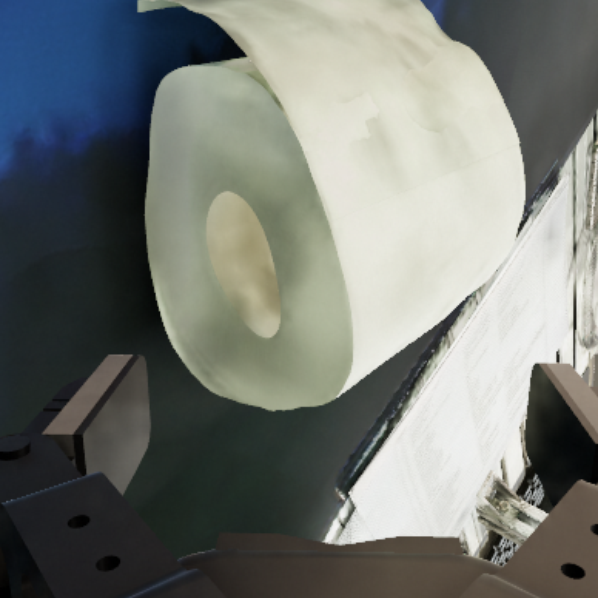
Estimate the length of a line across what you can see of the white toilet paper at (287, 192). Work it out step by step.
Real size ≈ 13.7 cm
Endpoints: (144, 215), (522, 156)
Apparent size = √((522 - 144)² + (215 - 156)²) = 383 px
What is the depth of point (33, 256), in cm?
21.2
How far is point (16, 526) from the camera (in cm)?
7.8
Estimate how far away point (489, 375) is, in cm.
54.4
